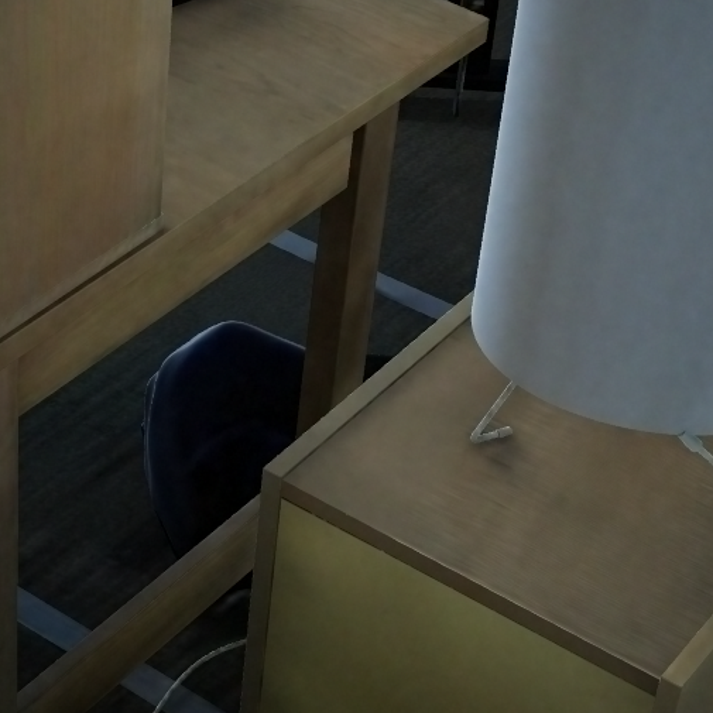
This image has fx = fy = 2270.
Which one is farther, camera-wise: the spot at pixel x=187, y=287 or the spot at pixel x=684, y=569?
My answer is the spot at pixel x=187, y=287.
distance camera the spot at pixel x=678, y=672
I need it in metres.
Around 1.74 m.
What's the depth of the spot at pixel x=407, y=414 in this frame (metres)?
It's 1.96 m away.
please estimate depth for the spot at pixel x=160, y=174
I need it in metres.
That's 2.02 m.
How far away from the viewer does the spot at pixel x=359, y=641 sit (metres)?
Somewhere near 1.92 m.
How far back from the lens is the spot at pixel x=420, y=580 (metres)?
It's 1.84 m away.
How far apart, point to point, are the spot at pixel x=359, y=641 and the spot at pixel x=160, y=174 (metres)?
0.45 m
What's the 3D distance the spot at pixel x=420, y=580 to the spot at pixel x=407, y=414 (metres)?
Looks like 0.18 m.
